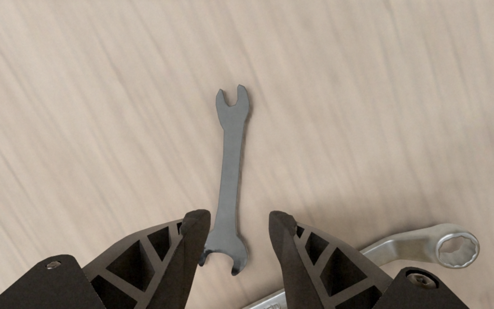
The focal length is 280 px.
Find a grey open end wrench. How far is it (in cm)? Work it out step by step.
Location: (219, 234)
Edge pixels: (224, 253), (241, 85)
Size in pixels = √((241 - 224)² + (253 - 85)²) = 169 px
True size ≈ 10.1 cm
Distance = focal length × true size / size in pixels = 280 × 10.1 / 169 = 16.7 cm
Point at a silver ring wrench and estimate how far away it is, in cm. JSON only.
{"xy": [412, 242], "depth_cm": 15.7}
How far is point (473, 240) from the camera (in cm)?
14.2
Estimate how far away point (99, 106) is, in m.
0.157
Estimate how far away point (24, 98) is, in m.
0.157
